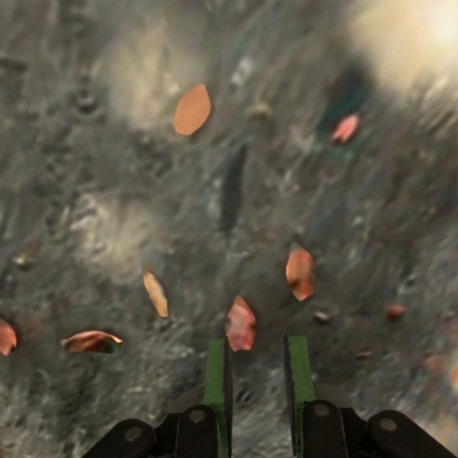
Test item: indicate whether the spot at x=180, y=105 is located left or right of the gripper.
Left.
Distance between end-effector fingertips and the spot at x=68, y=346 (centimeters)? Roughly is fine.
9 cm.
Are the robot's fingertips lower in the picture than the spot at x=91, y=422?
No.
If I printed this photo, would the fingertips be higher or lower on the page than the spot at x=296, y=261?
Lower.
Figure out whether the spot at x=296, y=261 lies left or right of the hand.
Right.
